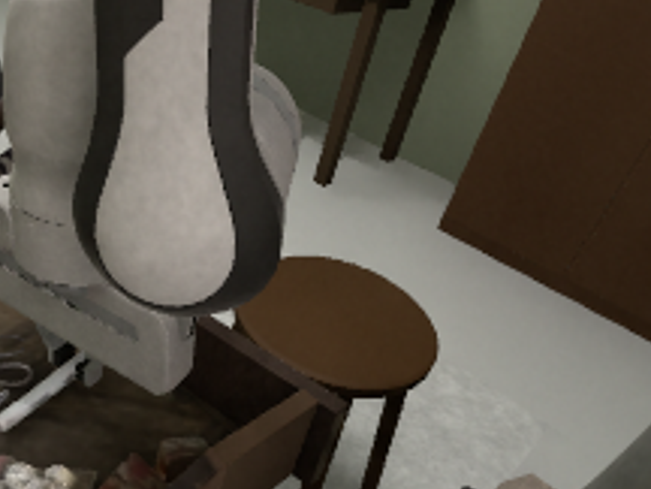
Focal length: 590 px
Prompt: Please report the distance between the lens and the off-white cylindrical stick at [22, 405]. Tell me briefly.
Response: Estimated at 0.403 meters.

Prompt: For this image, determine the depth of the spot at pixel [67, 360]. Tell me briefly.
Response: Somewhere near 0.459 meters.

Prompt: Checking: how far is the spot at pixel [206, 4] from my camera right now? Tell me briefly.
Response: Looks like 0.223 meters.

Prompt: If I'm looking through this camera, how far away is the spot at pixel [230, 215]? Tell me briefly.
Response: 0.249 meters, roughly.

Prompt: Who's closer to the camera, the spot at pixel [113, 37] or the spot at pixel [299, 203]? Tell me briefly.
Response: Closer: the spot at pixel [113, 37]

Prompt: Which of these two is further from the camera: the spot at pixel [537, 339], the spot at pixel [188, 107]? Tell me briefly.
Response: Looks like the spot at pixel [537, 339].

